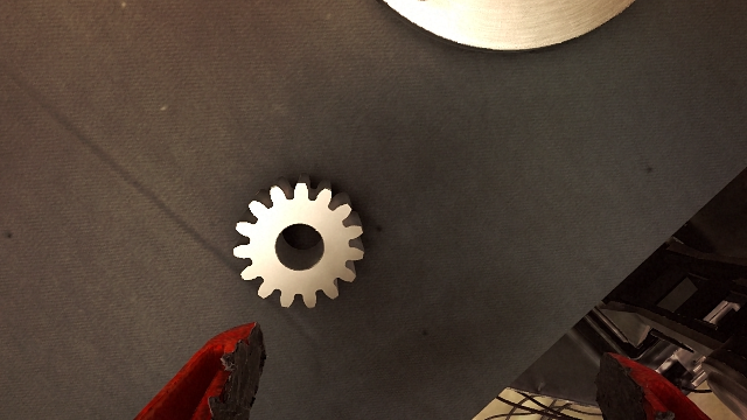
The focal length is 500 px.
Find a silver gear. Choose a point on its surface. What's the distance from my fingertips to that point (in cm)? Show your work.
Where the fingertips would meet: pixel (433, 367), depth ≈ 10.0 cm
Silver gear: pixel (292, 274), depth ≈ 16.2 cm
Forward = object depth - fingertip depth = 16.2 - 10.0 = 6.2 cm
Right of the fingertips ≈ -3.8 cm
Down from the fingertips ≈ -1.1 cm
Straight-line distance = √(forward² + right² + down²) = √(6.2² + (-3.8)² + (-1.1)²) = 7.4 cm
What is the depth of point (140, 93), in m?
0.17
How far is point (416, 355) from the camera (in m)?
0.20
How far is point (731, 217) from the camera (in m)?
0.84
